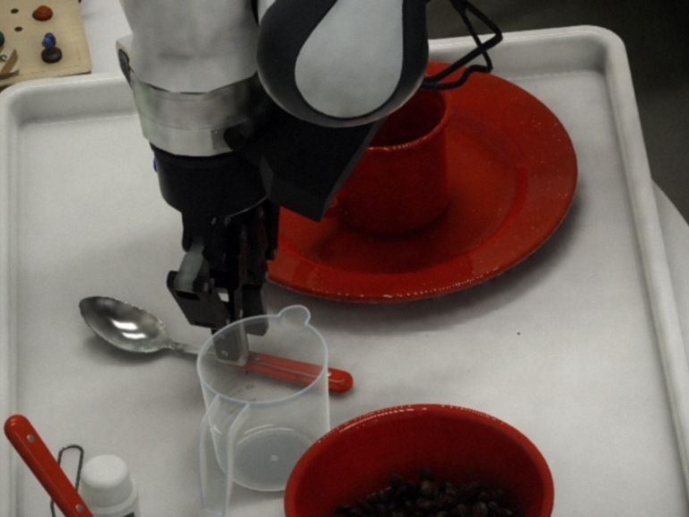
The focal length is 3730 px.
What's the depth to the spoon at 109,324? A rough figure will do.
The depth of the spoon at 109,324 is 2.5 meters.
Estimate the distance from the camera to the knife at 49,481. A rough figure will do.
The range from the camera to the knife at 49,481 is 2.2 meters.
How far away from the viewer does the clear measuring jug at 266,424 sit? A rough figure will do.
The clear measuring jug at 266,424 sits 2.3 meters from the camera.
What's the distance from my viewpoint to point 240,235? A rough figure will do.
In camera coordinates, point 240,235 has a depth of 2.4 meters.
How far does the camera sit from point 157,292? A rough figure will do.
In camera coordinates, point 157,292 has a depth of 2.5 meters.
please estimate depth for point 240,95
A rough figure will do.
Point 240,95 appears at a camera distance of 2.3 meters.
